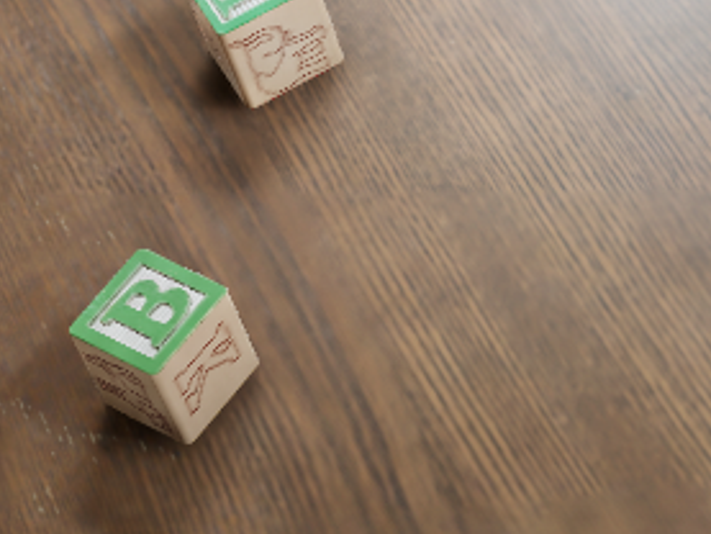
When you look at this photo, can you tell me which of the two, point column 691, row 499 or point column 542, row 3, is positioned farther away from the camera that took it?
point column 542, row 3
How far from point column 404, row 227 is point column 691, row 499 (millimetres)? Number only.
117
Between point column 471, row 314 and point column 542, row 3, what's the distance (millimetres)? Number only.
104
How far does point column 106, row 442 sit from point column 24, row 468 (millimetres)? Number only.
22
